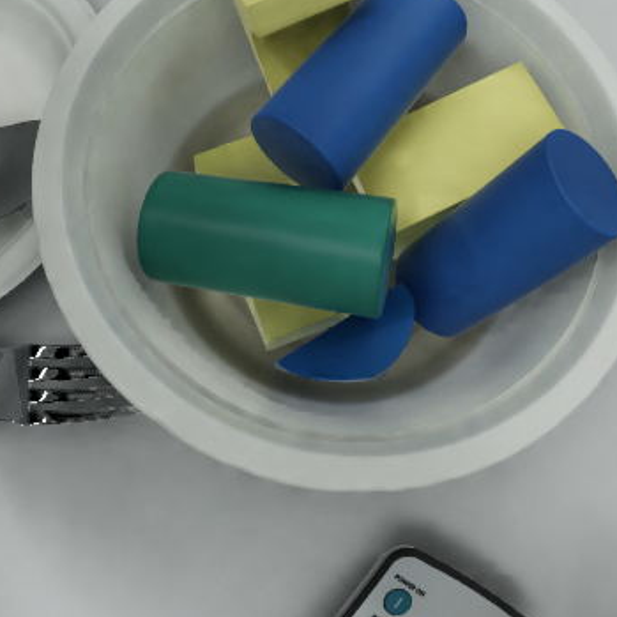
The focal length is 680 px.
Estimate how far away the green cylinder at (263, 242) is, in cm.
16.1
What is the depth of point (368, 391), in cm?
18.6
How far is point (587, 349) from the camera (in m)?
0.136
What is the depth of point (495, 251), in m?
0.154
